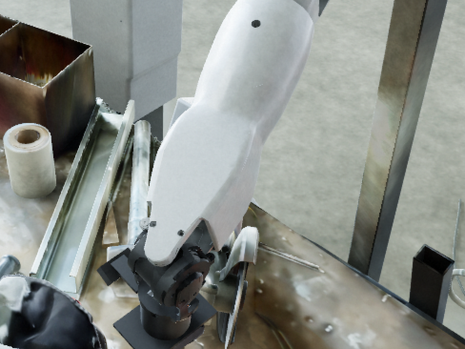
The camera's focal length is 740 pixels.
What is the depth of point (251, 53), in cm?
77.4
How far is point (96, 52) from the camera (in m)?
1.54
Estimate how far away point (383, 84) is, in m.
0.91
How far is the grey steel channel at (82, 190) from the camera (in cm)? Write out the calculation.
Actual size ≈ 7.6 cm
Edges: (64, 185), (108, 199)
Size in pixels = √((108 - 64)² + (199 - 185)²) = 46 px
Depth = focal length · actual size / size in pixels = 740 · 7.6 / 46 = 122.3 cm
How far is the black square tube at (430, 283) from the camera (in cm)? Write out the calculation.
Actual size ≈ 5.6 cm
Edges: (410, 279), (449, 287)
Size in pixels = √((449 - 410)² + (287 - 279)²) = 40 px
Depth = focal length · actual size / size in pixels = 740 · 5.6 / 40 = 103.6 cm
